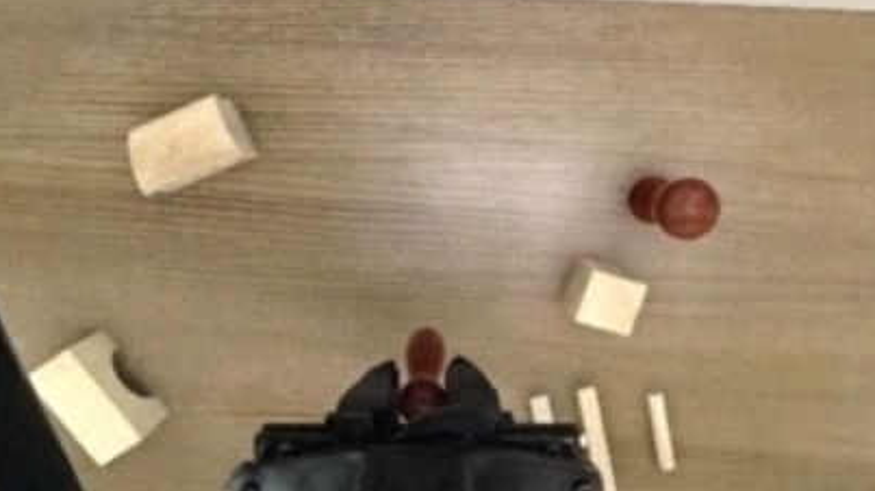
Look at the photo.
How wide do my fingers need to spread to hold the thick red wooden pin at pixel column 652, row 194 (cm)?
Best guess: 2.5 cm.
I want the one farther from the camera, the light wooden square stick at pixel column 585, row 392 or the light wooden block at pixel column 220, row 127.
The light wooden square stick sits farther back.
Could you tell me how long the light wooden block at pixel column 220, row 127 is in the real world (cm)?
Probably 5.5 cm.
